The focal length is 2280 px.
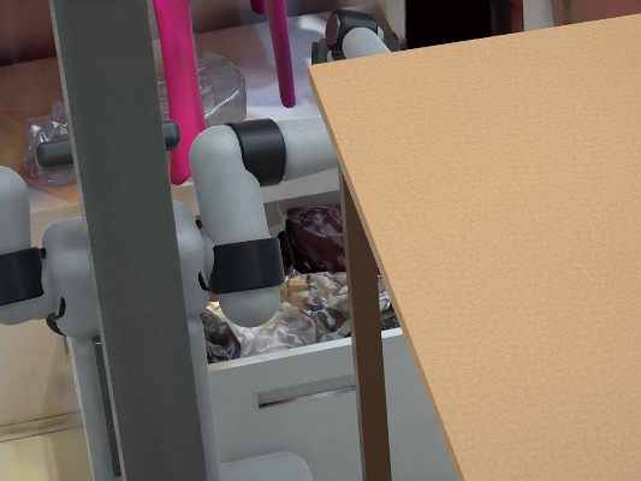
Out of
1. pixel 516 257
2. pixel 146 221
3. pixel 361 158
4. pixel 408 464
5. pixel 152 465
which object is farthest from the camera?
pixel 408 464

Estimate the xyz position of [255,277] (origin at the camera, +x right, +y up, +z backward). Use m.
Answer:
(-0.082, -0.046, -2.876)

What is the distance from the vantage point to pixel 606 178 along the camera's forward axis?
7.921 feet

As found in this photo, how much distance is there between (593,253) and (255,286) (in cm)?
67.7

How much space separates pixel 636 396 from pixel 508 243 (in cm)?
28.0

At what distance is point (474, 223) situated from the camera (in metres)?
2.363

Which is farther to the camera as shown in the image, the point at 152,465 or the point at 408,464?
the point at 408,464

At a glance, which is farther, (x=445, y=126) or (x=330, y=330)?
(x=330, y=330)

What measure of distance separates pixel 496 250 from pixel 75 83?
534mm

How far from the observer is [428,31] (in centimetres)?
400.7

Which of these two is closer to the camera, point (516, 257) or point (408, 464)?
point (516, 257)

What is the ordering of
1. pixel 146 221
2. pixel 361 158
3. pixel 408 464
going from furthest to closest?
pixel 408 464 → pixel 146 221 → pixel 361 158

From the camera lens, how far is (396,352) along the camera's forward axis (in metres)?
3.362

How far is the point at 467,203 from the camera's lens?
2.393m

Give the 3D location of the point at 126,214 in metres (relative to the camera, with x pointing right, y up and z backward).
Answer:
(-0.224, 0.030, -2.644)

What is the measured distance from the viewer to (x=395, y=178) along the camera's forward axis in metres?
2.444

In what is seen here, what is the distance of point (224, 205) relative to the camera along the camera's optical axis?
9.445 feet

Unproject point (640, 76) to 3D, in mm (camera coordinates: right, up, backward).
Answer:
(363, 186, -2584)

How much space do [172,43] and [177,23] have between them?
0.033 m

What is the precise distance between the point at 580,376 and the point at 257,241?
82.1 cm

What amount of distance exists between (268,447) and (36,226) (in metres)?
0.517

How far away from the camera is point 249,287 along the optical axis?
2875 mm

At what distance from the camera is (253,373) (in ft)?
10.904
